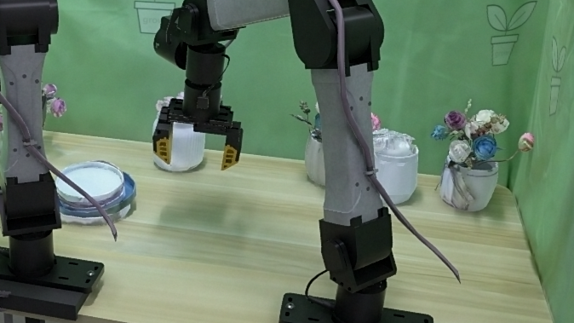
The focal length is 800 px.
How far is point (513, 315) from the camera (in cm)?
112.0
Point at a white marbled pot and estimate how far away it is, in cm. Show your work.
Position in the image: (462, 184)
Opposite edges: (436, 126), (498, 176)
Apparent span = sqrt((498 - 436)^2 + (176 - 126)^2) = 80 px
True span: about 15.0 cm
Distance from the camera = focal length * true span / apparent span = 800 * 15.0 / 80 = 150.0 cm
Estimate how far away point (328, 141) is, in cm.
98.5
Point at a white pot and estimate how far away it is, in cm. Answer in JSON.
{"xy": [313, 159], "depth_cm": 144.6}
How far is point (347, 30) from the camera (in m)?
0.925
